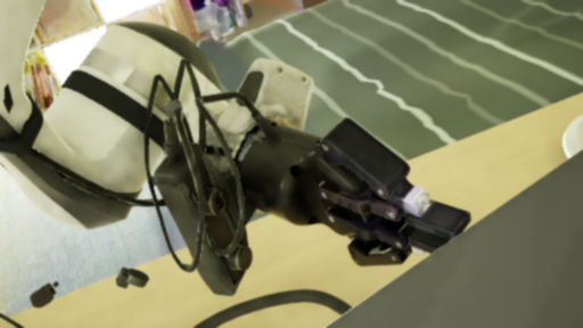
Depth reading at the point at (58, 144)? 36.4 centimetres.
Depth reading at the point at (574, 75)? 160.0 centimetres.
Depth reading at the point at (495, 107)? 157.1 centimetres.
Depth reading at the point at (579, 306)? 30.3 centimetres.
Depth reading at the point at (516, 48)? 179.3 centimetres.
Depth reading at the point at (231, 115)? 45.3 centimetres.
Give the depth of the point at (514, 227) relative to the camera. 33.5 centimetres.
